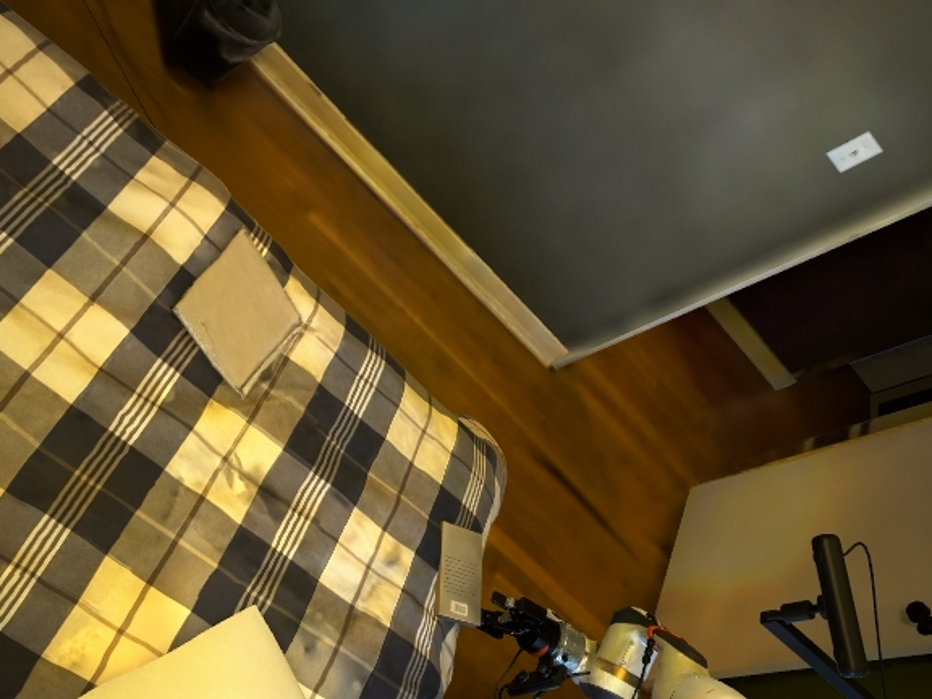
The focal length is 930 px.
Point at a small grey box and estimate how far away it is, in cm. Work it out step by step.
Position in the image: (458, 571)
Edge pixels: (456, 622), (460, 527)
Size in pixels = √((460 - 456)² + (622 - 527)²) = 95 px
Actual size ≈ 17.2 cm
Depth = focal length · actual size / size in pixels = 930 · 17.2 / 95 = 168.4 cm
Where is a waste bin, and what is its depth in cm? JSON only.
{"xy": [216, 46], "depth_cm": 244.7}
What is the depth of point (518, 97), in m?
2.560
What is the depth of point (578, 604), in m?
2.877
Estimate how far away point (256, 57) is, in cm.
274.1
